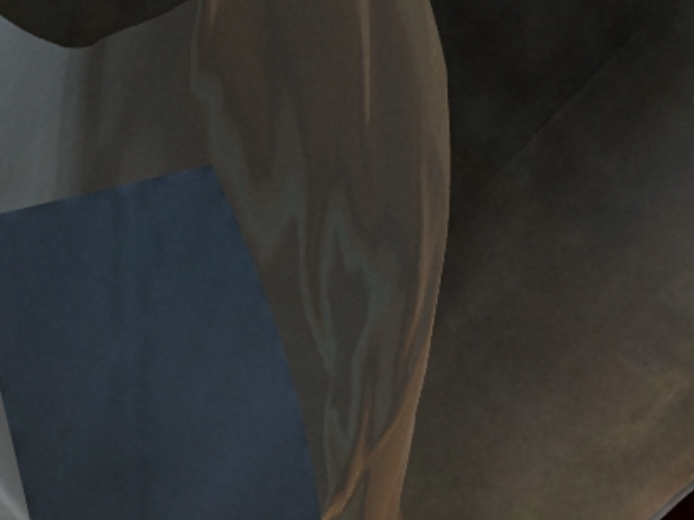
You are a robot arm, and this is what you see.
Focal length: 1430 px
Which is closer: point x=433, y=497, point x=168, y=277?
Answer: point x=168, y=277
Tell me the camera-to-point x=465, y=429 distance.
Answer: 163 mm
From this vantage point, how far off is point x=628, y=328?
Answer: 159 mm
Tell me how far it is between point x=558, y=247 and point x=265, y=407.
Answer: 70 mm
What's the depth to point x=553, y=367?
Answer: 160 mm
